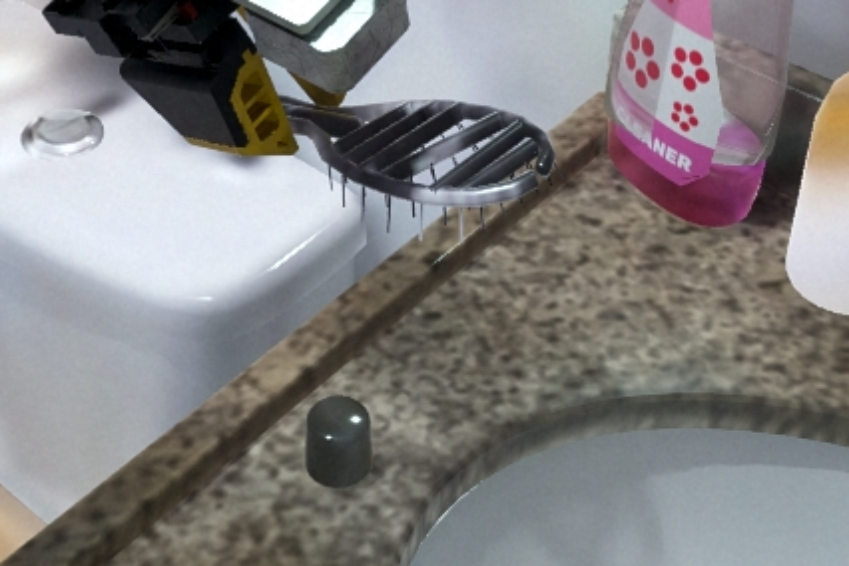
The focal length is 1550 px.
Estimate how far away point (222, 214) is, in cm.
94.1
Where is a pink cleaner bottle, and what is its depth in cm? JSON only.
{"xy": [690, 34], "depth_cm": 64.6}
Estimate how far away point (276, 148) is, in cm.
59.1
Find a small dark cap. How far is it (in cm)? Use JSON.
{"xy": [327, 449], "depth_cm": 56.0}
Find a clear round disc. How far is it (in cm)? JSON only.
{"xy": [54, 138], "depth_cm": 99.1}
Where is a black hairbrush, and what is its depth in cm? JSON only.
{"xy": [365, 162], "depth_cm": 55.3}
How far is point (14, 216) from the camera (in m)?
0.935
